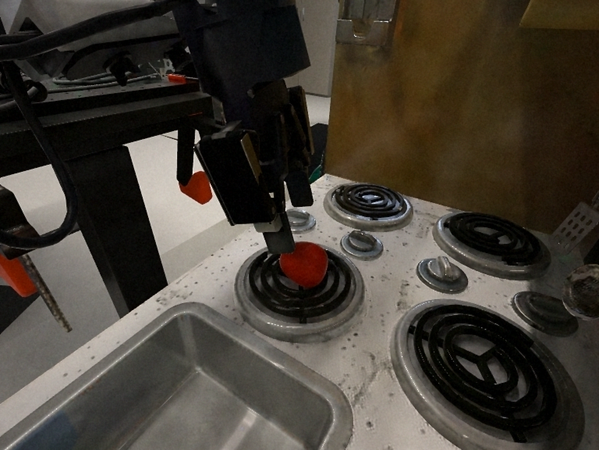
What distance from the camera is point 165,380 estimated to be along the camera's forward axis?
274 mm

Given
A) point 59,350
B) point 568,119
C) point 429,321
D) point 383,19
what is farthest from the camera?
point 59,350

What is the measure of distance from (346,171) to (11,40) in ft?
1.50

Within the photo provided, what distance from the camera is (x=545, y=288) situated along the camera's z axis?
1.066 feet

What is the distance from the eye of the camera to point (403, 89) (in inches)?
16.90

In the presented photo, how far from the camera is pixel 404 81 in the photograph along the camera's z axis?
42.4 centimetres

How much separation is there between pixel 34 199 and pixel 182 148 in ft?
5.20

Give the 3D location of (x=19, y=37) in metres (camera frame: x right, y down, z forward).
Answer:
(-0.130, -0.087, 0.138)

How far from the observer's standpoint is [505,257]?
1.114 ft

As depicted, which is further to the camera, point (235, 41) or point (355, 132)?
point (355, 132)

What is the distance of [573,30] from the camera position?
318mm

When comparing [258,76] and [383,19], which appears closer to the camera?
[258,76]

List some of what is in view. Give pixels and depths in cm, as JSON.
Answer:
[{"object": "red fruit", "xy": [313, 262], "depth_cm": 27.0}, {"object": "slotted grey plate", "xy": [584, 208], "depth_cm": 27.2}, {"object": "hob knob", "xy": [544, 307], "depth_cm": 28.6}]

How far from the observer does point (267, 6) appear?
0.523 ft

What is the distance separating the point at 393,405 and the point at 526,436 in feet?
0.28

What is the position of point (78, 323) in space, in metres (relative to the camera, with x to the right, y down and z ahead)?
(-0.689, 0.305, 0.927)

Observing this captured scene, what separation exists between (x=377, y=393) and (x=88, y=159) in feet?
1.34

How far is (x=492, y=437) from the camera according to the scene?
0.19m
